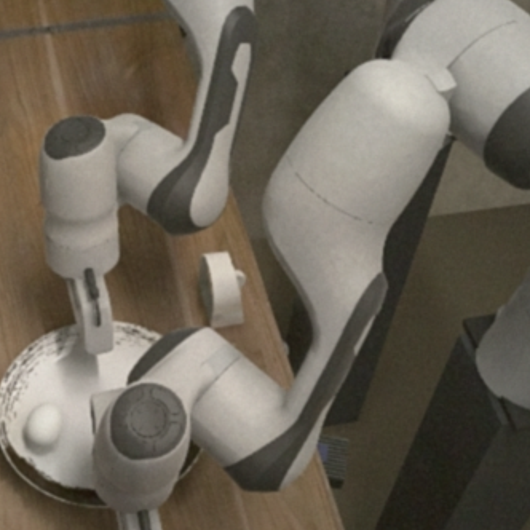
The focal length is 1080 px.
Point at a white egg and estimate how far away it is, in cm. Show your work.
Position in the image: (45, 423)
Edge pixels: (43, 402), (43, 446)
Apparent size = 446 - 402 = 44 px
True size ~ 5.3 cm
Depth = focal length * true size / apparent size = 1080 * 5.3 / 44 = 130.1 cm
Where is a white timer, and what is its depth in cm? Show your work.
Position in the image: (227, 310)
Edge pixels: (221, 252), (221, 326)
Apparent size = 326 - 252 = 74 px
True size ~ 10.1 cm
Depth = focal length * true size / apparent size = 1080 * 10.1 / 74 = 147.4 cm
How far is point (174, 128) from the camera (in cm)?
166.9
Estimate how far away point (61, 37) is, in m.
1.798
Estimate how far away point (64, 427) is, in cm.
130.2
